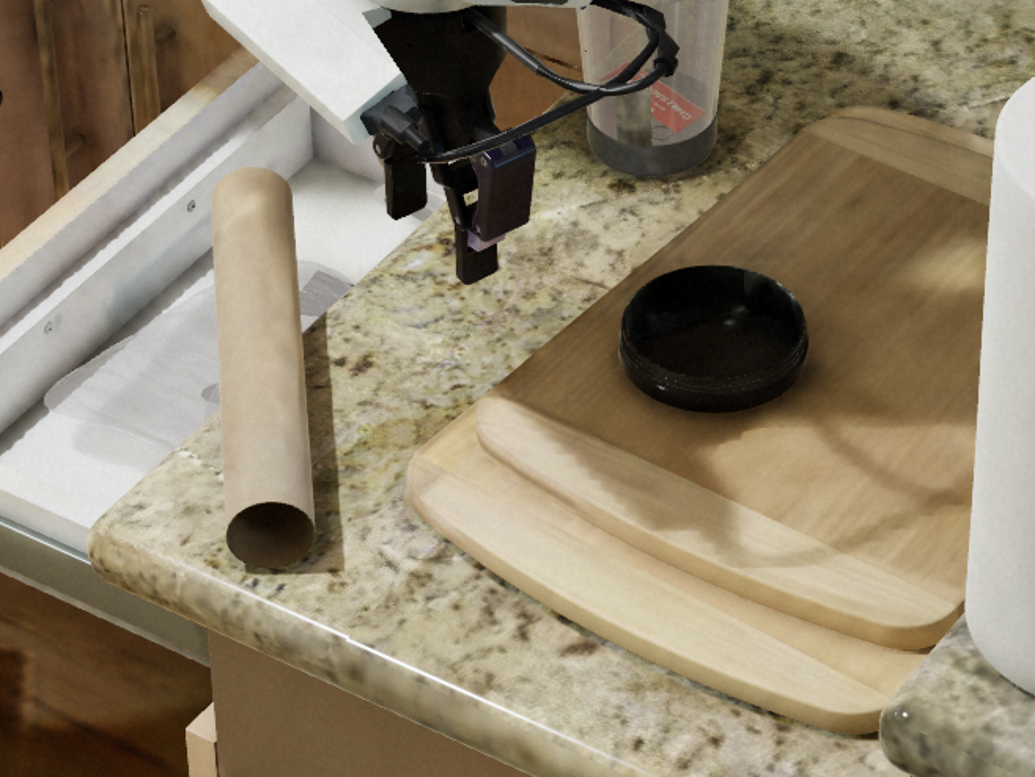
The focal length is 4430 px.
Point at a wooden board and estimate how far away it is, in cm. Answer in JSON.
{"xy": [834, 688], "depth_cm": 217.1}
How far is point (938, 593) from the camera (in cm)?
219.6
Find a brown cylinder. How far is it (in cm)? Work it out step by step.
Position in the image: (269, 323)
Endpoints: (218, 370), (303, 364)
Apparent span = √((303 - 218)² + (370 - 364)²) = 85 px
Physical span ≈ 4.5 cm
Depth = focal length × physical span / apparent span = 4430 × 4.5 / 85 = 234.5 cm
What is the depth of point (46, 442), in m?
2.549
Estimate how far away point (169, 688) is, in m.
3.439
